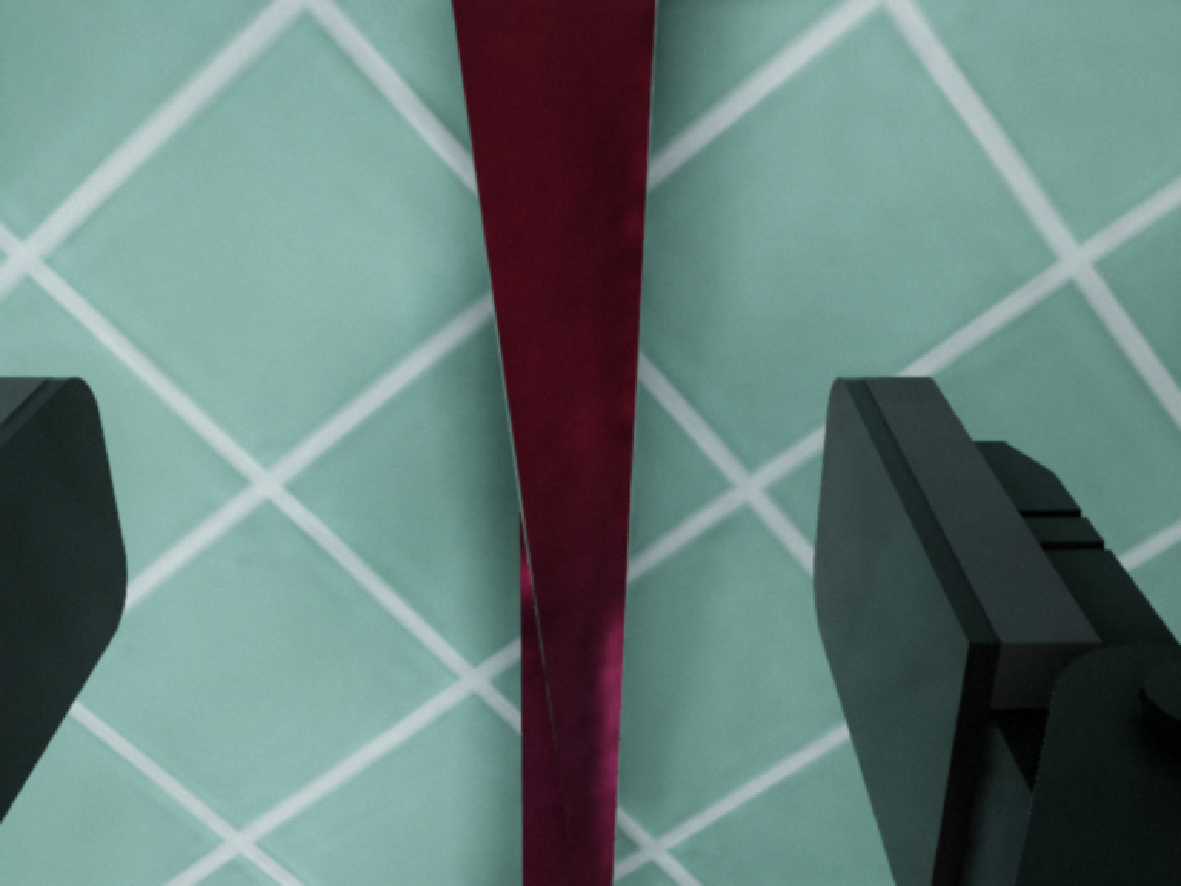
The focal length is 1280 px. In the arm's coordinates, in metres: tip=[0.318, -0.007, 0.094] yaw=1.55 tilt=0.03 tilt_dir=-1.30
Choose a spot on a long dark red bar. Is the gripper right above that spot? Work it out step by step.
Long dark red bar: at (577, 173)
Where the gripper would land: (500, 348)
Offset right in the picture ~ 0.008 m
Offset up in the picture ~ 0.018 m
Picture right, in the arm's axes = (cos(yaw), sin(yaw)) = (cos(1.55), sin(1.55)) = (0.021, 1.000)
Picture up, in the arm's axes = (-sin(yaw), cos(yaw)) = (-1.000, 0.021)
Move = offset right * picture right + offset up * picture up = 0.008 * (0.021, 1.000) + 0.018 * (-1.000, 0.021) = (-0.018, 0.008) m
New position = tip + move = (0.318, -0.007) + (-0.018, 0.008) = (0.300, 0.001) m
Distance to move = sqrt((-0.018)**2 + 0.008**2) = 0.01970 m
Lined up (within 0.02 m)? 0.01970 < 0.02, so yes
